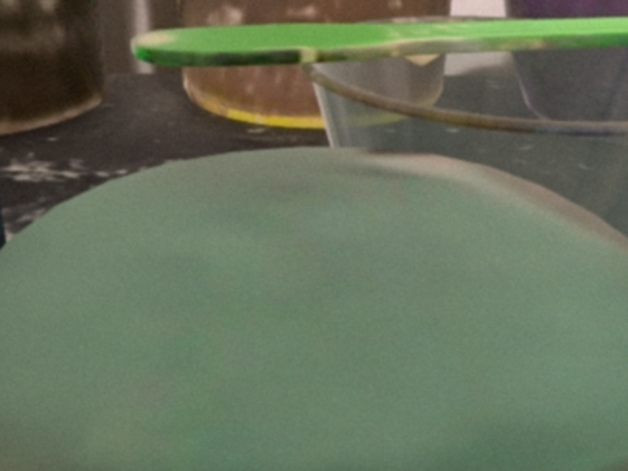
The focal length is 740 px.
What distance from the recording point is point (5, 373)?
2.00 inches

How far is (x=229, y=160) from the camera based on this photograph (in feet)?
0.292

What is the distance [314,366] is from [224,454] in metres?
0.011

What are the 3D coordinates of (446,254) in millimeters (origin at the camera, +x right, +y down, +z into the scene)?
(12, 2, 68)

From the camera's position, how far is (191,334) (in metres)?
0.055

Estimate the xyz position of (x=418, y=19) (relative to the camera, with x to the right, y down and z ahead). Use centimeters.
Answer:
(2.9, -6.0, 21.0)

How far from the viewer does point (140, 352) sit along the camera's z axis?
53 mm

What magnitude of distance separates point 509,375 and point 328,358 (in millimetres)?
13

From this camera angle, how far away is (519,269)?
0.215ft

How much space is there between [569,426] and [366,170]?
0.046 m

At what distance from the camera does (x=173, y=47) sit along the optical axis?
0.511 ft

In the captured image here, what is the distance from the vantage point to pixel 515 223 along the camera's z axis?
7.5 centimetres

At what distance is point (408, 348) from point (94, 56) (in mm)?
292

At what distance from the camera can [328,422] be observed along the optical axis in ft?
0.153
